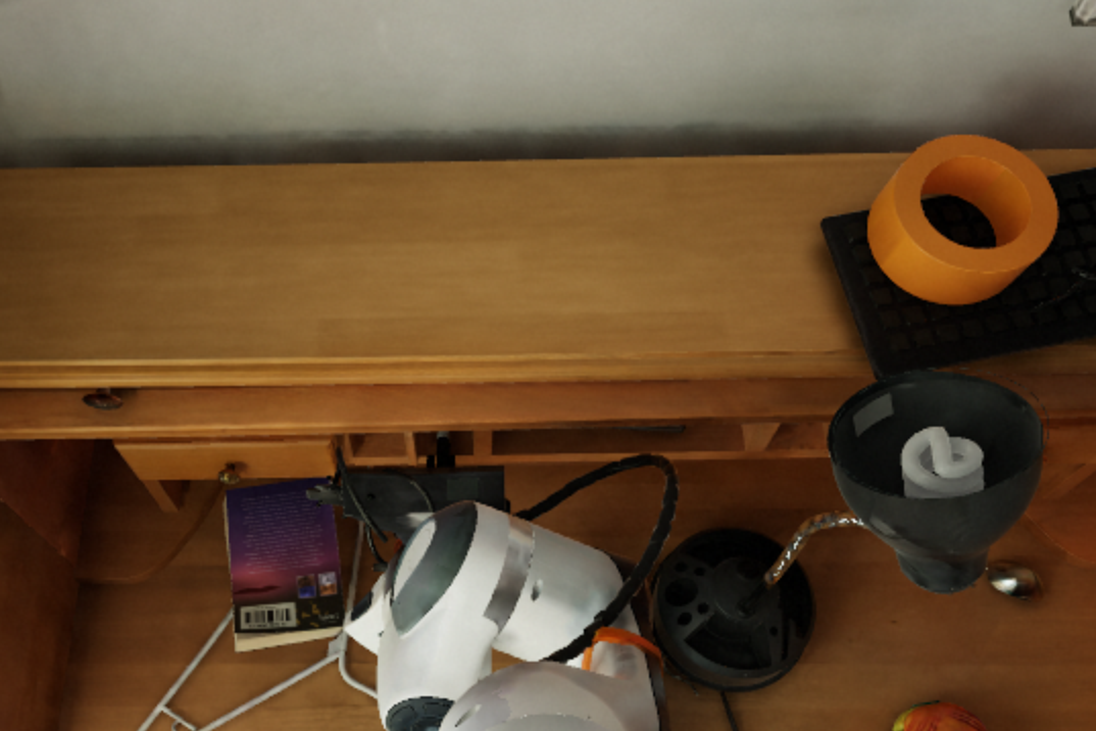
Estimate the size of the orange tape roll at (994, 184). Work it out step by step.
Actual size ≈ 13.0 cm
Edges: (895, 283), (1024, 155)
Size in the image = √((1024 − 895)² + (283 − 155)²) = 182 px
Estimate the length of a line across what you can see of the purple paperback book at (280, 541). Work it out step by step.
Actual size ≈ 16.4 cm
Edges: (275, 484), (291, 642)
Size in the image = √((291 − 275)² + (642 − 484)²) = 159 px
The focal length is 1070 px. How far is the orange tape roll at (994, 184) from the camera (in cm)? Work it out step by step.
Distance = focal length × actual size ÷ size in the image = 1070 × 13.0 ÷ 182 = 76.4 cm
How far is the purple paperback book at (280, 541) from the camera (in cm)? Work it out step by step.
Distance = focal length × actual size ÷ size in the image = 1070 × 16.4 ÷ 159 = 110.4 cm
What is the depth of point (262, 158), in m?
0.958
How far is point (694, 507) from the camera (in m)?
1.215
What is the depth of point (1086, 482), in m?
1.194
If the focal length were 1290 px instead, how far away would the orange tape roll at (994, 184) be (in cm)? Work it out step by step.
Distance = focal length × actual size ÷ size in the image = 1290 × 13.0 ÷ 182 = 92.1 cm
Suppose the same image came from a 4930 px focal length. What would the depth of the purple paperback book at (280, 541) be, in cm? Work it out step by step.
Distance = focal length × actual size ÷ size in the image = 4930 × 16.4 ÷ 159 = 508.5 cm
